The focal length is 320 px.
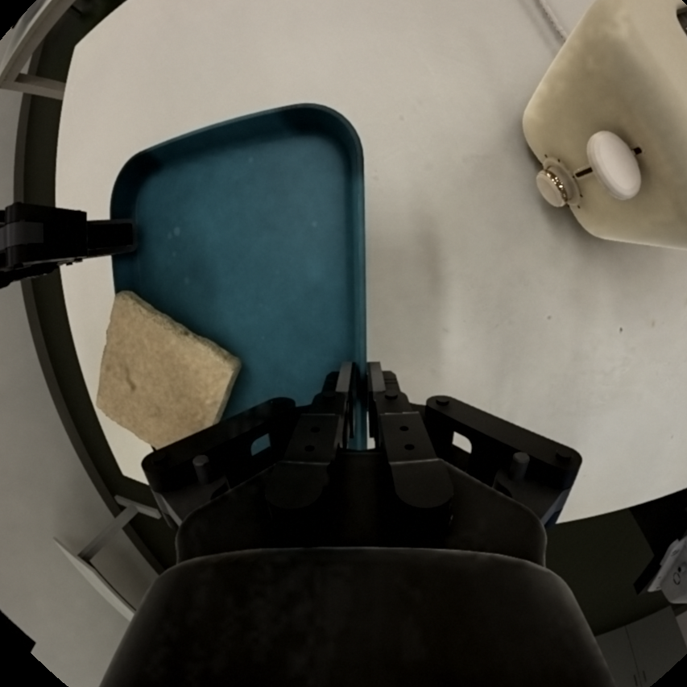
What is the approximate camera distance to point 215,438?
9.0cm

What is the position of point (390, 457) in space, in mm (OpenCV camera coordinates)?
(11, 28, 73)

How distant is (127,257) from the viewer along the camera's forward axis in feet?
0.57

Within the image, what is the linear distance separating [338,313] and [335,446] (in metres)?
0.09

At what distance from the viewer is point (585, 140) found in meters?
0.11

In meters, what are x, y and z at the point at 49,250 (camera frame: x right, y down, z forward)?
(-0.130, -0.038, 0.093)

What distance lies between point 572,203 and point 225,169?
22.5 centimetres

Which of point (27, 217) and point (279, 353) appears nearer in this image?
point (27, 217)

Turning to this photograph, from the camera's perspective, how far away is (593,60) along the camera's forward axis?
0.06 m

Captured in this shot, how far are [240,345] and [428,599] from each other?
0.17 metres

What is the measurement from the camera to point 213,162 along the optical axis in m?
0.15

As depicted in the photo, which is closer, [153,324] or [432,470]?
[432,470]

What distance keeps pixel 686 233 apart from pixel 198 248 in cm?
25.6

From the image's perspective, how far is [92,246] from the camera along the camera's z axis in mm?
138

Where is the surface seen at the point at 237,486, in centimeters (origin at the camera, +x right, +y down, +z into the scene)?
(-2.7, 3.6, 7.2)

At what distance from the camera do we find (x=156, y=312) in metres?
0.17

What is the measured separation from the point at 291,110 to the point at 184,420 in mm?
185

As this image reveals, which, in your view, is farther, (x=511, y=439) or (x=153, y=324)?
(x=153, y=324)

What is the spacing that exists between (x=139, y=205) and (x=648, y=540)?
79.4 cm

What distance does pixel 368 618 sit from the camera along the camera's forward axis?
0.064 feet

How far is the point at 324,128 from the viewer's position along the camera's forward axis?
0.423 feet

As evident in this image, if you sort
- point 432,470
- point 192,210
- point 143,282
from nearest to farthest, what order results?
point 432,470 → point 192,210 → point 143,282

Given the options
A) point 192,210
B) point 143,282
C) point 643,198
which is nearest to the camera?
point 643,198
